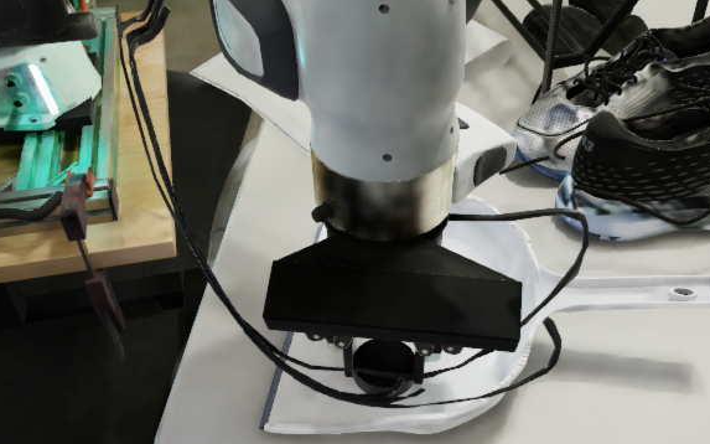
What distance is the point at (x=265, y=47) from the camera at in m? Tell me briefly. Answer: The point at (x=265, y=47) sits 0.439 m from the camera.
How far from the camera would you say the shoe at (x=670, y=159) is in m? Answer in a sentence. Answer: The shoe at (x=670, y=159) appears at a camera distance of 0.685 m.
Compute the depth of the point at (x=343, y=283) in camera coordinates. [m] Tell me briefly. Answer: The depth of the point at (x=343, y=283) is 0.451 m.
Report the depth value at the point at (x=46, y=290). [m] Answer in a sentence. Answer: From the lens, the point at (x=46, y=290) is about 1.915 m away.
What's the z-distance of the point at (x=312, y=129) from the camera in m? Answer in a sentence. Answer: The camera sees the point at (x=312, y=129) at a depth of 0.466 m.
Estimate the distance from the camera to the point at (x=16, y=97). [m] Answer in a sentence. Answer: The point at (x=16, y=97) lies at roughly 1.058 m from the camera.
